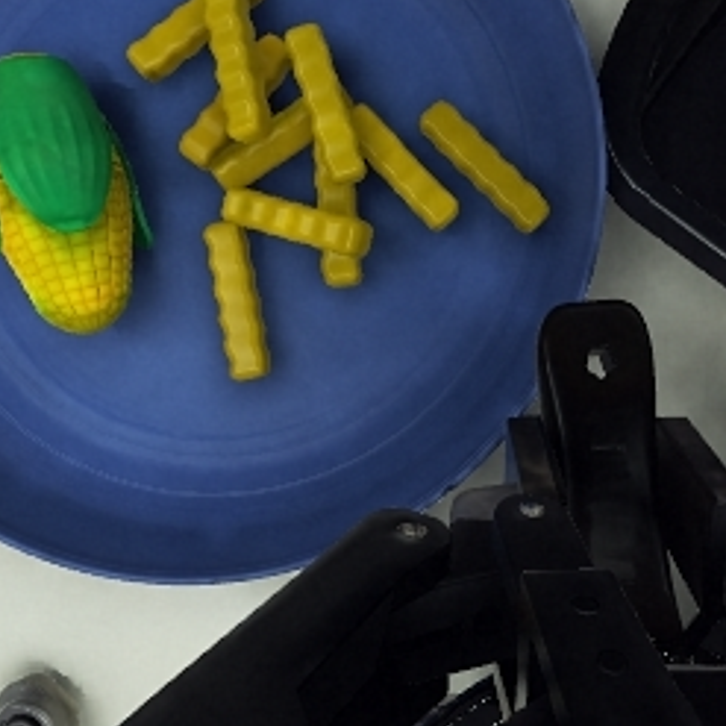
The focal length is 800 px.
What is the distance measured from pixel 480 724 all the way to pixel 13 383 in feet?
0.635

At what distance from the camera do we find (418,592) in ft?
0.376

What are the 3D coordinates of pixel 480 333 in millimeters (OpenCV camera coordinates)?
(39, -10, 261)

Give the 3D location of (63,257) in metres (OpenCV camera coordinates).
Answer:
(-0.086, -0.031, 0.240)

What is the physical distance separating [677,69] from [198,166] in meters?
0.165

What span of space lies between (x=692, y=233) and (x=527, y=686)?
0.572ft

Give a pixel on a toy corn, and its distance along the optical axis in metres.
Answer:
[19,113], 0.237 metres

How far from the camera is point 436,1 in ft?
0.862

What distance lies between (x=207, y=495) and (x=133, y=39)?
155mm

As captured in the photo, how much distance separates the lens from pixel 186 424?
27.5cm

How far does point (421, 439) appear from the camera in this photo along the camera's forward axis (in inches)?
10.27

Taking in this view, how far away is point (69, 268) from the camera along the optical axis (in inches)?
9.49

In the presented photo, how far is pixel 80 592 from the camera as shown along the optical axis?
0.950 feet

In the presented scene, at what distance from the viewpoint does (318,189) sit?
0.844 ft

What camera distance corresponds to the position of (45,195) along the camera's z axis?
234mm
